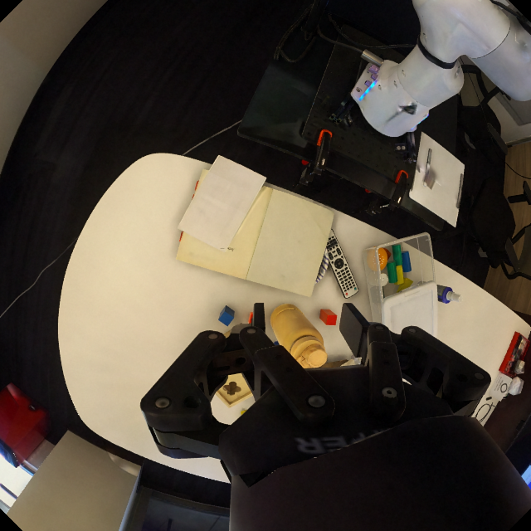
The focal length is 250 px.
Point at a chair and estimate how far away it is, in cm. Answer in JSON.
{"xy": [494, 210], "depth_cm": 107.2}
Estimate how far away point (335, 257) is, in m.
0.66
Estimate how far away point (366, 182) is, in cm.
52.4
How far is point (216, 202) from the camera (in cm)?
59.4
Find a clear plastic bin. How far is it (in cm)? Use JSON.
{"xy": [421, 259], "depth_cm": 64.3}
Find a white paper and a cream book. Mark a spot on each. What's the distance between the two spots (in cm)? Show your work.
White paper: pixel (224, 214), depth ≈ 59.9 cm
Cream book: pixel (282, 230), depth ≈ 61.8 cm
Offset across the image ≈ 14.9 cm
Depth offset = 61.8 - 59.9 = 1.9 cm
Total distance = √(offset across the image² + depth offset²) = √(14.9² + 1.9²) = 15.0 cm
